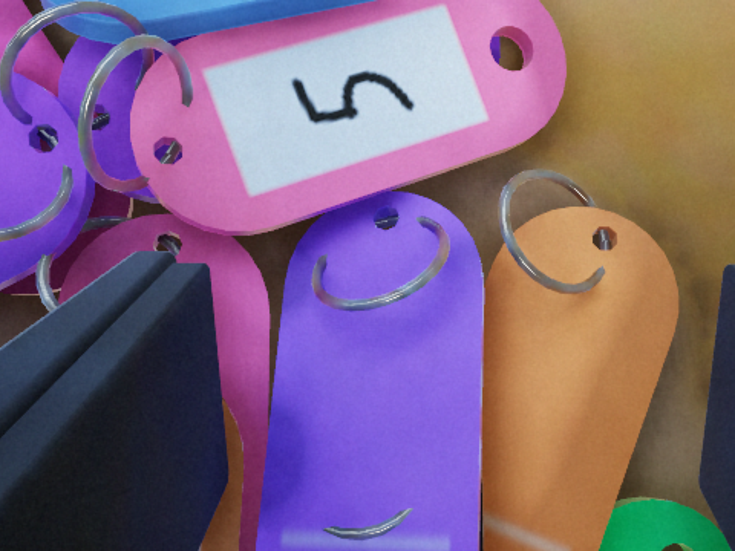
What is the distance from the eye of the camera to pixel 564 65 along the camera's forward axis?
9.5 centimetres

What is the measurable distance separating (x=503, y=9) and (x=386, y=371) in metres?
0.043

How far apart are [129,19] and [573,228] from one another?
0.168 feet

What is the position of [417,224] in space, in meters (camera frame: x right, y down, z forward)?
(0.005, -0.006, 0.089)

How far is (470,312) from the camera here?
8.4cm

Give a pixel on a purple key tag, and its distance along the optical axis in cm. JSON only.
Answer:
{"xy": [417, 404], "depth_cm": 8.2}

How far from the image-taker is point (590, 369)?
0.292ft

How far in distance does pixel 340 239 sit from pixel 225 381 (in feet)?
0.063

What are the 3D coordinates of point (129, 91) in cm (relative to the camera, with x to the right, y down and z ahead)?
(-2.5, -1.9, 8.7)

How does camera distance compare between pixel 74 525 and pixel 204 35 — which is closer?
pixel 74 525

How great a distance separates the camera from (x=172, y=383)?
64 millimetres

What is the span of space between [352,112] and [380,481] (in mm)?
38

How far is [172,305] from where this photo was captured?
64 millimetres

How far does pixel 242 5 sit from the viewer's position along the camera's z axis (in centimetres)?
8.5

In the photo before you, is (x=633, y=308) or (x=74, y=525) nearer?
(x=74, y=525)

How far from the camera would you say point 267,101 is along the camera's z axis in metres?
0.087

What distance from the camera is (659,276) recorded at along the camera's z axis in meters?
0.091
